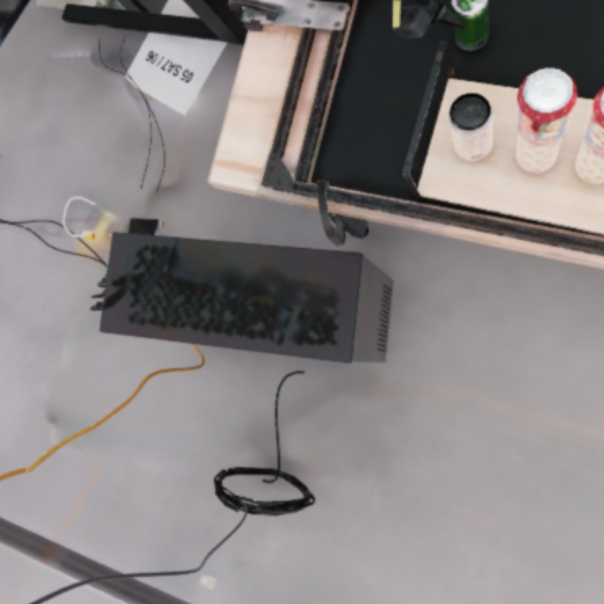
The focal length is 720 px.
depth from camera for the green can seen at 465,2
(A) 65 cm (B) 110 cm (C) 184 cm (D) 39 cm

(B)

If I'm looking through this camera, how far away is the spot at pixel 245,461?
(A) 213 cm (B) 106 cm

(A)

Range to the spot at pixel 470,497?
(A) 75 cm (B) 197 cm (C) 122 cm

(B)

